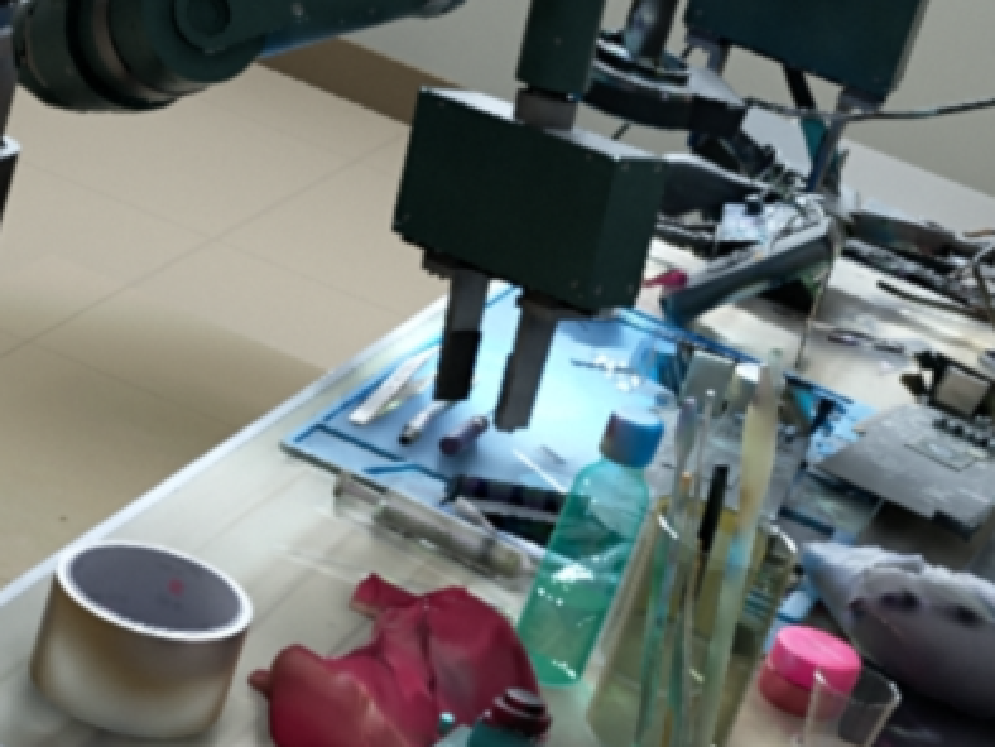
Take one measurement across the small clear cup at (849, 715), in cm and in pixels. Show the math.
True span ≈ 3.9 cm
Edge pixels: (808, 707), (883, 722)
Span in the image = √((883 - 808)² + (722 - 707)²) = 76 px
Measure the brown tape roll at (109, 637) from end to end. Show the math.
True span ≈ 8.8 cm
Edge pixels: (43, 611), (236, 666)
Span in the image = √((236 - 43)² + (666 - 611)²) = 201 px
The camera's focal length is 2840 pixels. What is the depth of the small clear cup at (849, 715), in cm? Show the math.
Depth = focal length · true span / span in the image = 2840 · 3.9 / 76 = 145.7 cm
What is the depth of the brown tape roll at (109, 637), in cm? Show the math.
Depth = focal length · true span / span in the image = 2840 · 8.8 / 201 = 124.3 cm
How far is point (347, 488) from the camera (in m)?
1.532
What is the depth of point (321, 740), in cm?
127.2
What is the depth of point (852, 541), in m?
1.700
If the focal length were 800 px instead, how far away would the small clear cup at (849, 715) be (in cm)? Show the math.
Depth = focal length · true span / span in the image = 800 · 3.9 / 76 = 41.1 cm
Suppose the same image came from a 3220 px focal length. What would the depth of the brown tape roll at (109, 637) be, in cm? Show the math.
Depth = focal length · true span / span in the image = 3220 · 8.8 / 201 = 141.0 cm
